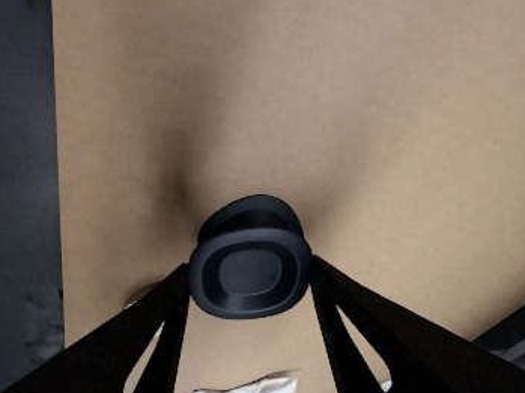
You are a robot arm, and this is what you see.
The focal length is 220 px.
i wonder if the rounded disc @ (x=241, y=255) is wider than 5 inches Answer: No.
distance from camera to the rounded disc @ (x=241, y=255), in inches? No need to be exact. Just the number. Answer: 4
